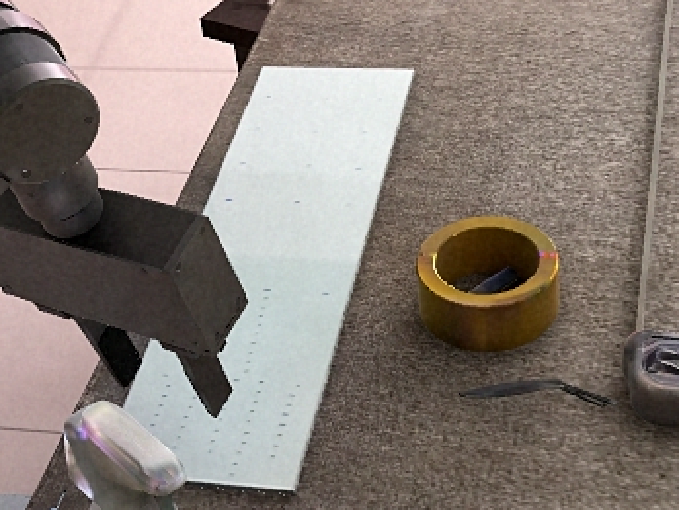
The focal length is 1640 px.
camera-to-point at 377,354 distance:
1206 millimeters
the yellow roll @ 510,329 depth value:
1183 millimeters
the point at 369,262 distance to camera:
1287 millimeters
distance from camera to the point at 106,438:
789 millimeters
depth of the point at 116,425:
794 millimeters
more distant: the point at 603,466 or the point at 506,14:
the point at 506,14
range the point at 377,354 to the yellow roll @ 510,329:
99 millimeters
